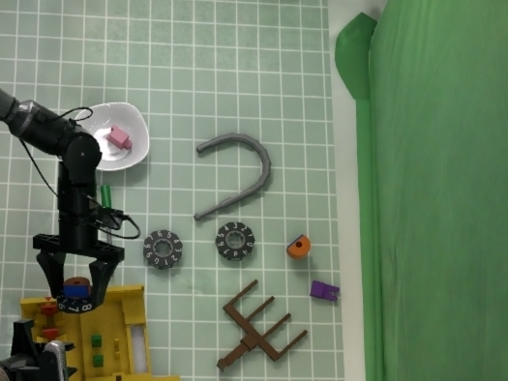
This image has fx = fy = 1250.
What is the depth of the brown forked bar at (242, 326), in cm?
210.0
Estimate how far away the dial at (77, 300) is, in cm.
187.5
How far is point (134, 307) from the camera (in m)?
2.02
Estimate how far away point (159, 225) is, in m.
2.12
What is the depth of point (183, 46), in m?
2.25
